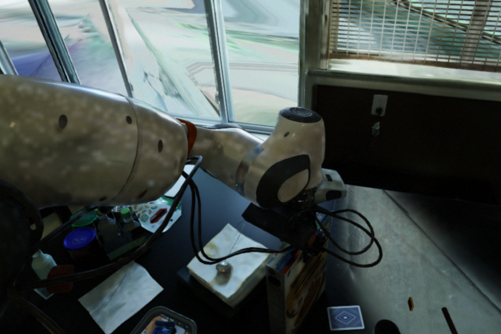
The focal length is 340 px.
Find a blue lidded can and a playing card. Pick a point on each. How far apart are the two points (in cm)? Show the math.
Blue lidded can: at (80, 257), depth ≈ 102.0 cm
Playing card: at (350, 319), depth ≈ 89.0 cm
Gap in the image plane ≈ 79.4 cm
Depth gap = 102.0 - 89.0 = 13.0 cm
Total distance = √(gap in the image plane² + depth gap²) = √(79.4² + 13.0²) = 80.5 cm
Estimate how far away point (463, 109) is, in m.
1.593
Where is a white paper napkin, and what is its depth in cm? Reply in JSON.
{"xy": [121, 290], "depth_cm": 95.3}
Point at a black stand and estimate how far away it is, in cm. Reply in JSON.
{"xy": [202, 292], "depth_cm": 91.4}
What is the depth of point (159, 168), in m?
0.322
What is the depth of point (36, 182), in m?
0.248
